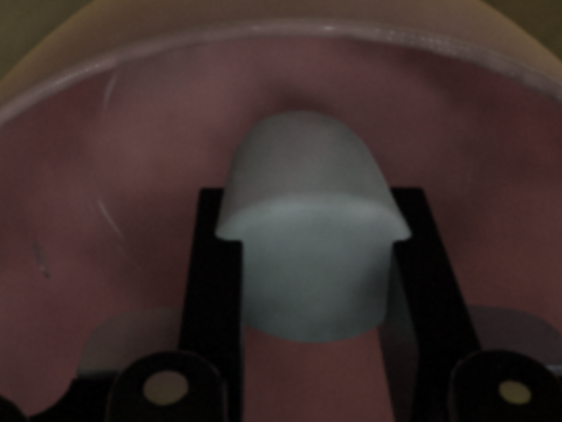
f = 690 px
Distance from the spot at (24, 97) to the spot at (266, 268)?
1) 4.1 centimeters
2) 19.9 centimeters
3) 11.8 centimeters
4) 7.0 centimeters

1

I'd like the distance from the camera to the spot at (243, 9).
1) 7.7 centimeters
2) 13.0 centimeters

1

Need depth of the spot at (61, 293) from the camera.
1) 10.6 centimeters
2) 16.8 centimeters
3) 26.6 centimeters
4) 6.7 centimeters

2

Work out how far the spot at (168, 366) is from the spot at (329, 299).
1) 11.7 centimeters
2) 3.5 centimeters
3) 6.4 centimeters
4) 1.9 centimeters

2

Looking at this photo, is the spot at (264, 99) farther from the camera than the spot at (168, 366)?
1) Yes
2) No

1

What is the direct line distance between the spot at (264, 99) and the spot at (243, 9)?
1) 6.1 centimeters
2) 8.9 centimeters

2

